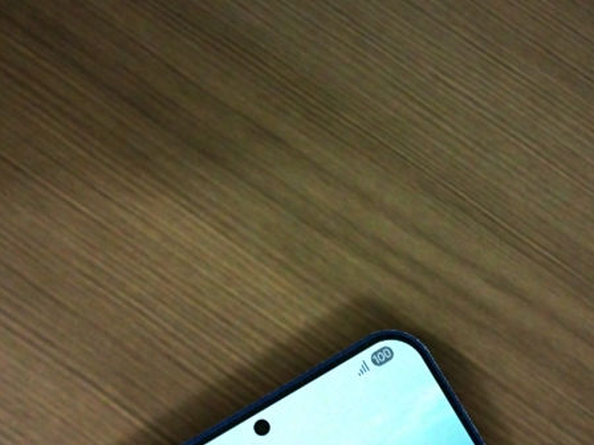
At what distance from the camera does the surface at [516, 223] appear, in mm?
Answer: 228 millimetres
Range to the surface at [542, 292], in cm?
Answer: 22.3 centimetres
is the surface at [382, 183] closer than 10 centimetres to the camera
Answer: no
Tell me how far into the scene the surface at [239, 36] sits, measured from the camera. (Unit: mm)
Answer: 231 millimetres
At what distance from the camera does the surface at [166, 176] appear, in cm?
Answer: 21.9 centimetres
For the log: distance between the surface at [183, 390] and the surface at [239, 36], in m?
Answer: 0.085 metres
